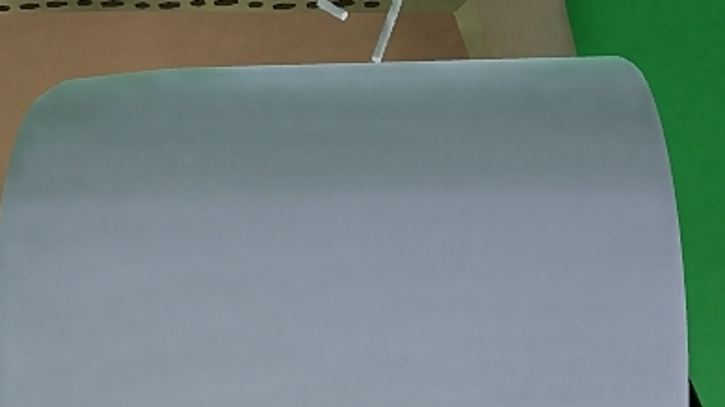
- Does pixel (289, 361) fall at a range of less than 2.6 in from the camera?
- No
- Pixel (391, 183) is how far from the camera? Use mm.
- Roughly 113 mm
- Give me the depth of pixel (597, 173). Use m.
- Roughly 0.11 m
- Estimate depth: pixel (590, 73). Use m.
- Roughly 0.12 m
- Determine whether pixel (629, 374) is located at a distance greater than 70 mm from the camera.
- Yes
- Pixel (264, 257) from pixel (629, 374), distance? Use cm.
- Roughly 3 cm
